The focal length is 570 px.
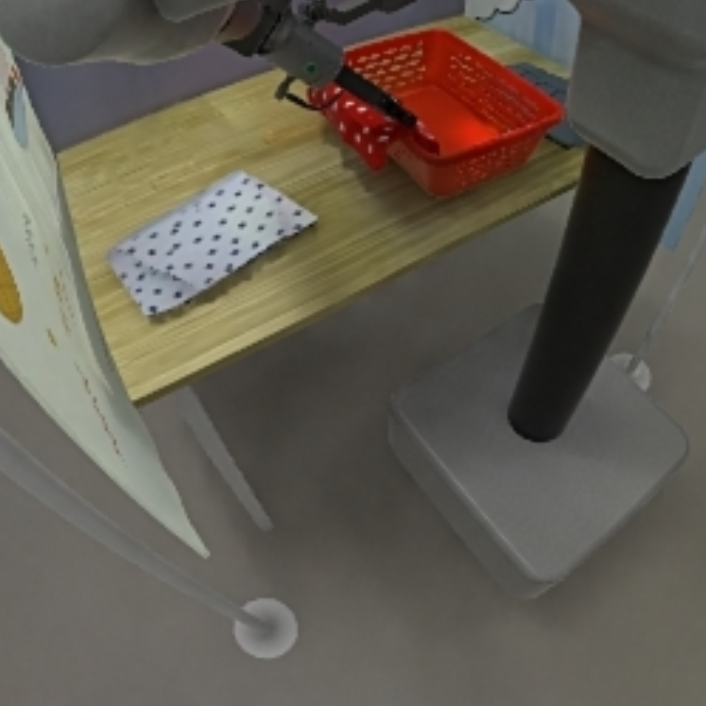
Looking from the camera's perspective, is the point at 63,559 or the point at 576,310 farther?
the point at 63,559

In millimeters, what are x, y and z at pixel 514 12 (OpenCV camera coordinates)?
(355, -730, 1052)

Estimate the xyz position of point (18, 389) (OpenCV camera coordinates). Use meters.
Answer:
(-0.998, 0.147, 1.525)

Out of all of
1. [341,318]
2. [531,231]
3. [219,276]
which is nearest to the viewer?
[219,276]

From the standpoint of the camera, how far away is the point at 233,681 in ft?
3.611

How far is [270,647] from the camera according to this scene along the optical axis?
3.723 feet

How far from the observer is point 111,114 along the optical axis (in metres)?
0.952

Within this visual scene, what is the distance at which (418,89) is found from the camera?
981mm

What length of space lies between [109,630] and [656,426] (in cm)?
129.0

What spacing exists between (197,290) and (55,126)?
515mm

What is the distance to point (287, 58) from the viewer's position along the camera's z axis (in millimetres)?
530

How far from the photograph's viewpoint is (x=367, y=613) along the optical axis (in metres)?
1.180

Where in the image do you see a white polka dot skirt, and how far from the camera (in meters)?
[231, 228], 0.769 meters

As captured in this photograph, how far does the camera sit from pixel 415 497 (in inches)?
52.20

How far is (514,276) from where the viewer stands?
1.677 metres

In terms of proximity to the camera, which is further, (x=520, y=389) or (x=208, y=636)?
(x=208, y=636)

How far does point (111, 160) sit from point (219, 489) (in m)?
0.808

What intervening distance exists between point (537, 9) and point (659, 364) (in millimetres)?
1015

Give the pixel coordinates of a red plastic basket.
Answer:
[472,137]
